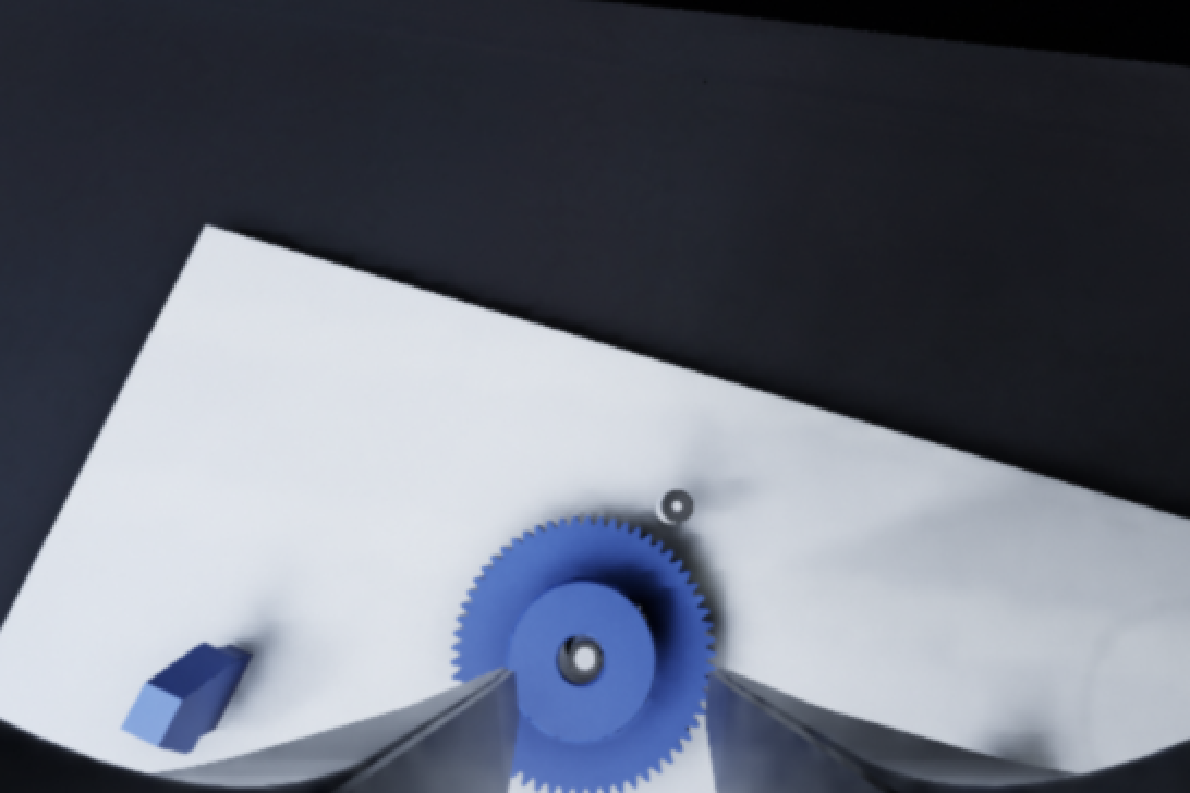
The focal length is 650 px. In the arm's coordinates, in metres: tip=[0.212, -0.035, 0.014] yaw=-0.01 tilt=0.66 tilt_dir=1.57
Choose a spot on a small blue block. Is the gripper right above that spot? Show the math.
Small blue block: pixel (210, 687)
Where the gripper would land: (612, 651)
Offset right in the picture ≈ -0.090 m
Offset up in the picture ≈ -0.008 m
Picture right, in the arm's axes = (cos(yaw), sin(yaw)) = (cos(-0.01), sin(-0.01)) = (1.000, -0.010)
Picture up, in the arm's axes = (-sin(yaw), cos(yaw)) = (0.010, 1.000)
Move = offset right · picture right + offset up · picture up = -0.090 · (1.000, -0.010) + (-0.008) · (0.010, 1.000) = (-0.090, -0.007) m
New position = tip + move = (0.212, -0.035) + (-0.090, -0.007) = (0.122, -0.042) m
Distance to move = √((-0.090)² + (-0.007)²) = 0.090 m
Lined up (within 0.02 m)? 0.090 ≥ 0.02, so no
